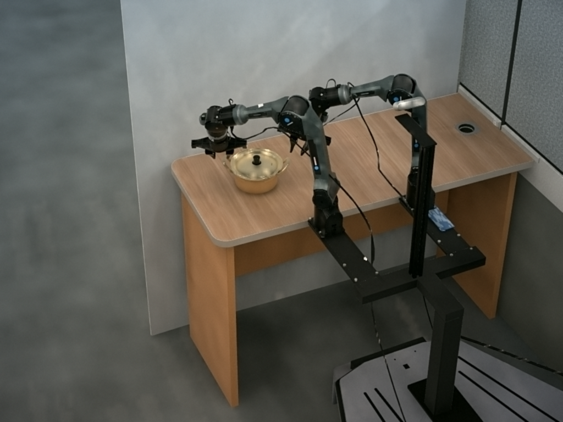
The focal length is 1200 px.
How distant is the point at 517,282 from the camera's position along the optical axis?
419.3 cm

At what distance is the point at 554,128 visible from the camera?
3.74 metres

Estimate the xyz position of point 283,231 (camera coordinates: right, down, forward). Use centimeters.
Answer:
(0.6, 6.2, 361.1)

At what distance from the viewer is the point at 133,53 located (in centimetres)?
357.3

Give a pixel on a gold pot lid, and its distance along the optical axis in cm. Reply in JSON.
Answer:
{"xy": [258, 157], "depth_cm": 370.8}

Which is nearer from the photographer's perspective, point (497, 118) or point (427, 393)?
point (427, 393)

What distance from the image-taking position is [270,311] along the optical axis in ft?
14.39

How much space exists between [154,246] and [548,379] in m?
1.43

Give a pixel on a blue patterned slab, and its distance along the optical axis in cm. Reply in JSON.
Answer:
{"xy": [440, 220], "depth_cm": 362.8}

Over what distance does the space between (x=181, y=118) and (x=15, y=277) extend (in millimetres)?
1151

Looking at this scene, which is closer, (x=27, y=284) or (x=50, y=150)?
(x=27, y=284)

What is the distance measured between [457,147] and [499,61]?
0.31 metres

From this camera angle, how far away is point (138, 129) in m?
3.74

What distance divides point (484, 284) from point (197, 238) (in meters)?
1.12

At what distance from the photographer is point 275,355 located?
420.9 cm

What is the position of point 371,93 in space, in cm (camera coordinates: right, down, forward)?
(26.2, -34.2, 346.6)

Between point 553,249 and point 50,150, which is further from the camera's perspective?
point 50,150

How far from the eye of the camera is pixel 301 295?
445.3 centimetres

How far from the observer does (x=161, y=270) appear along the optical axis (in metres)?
4.12
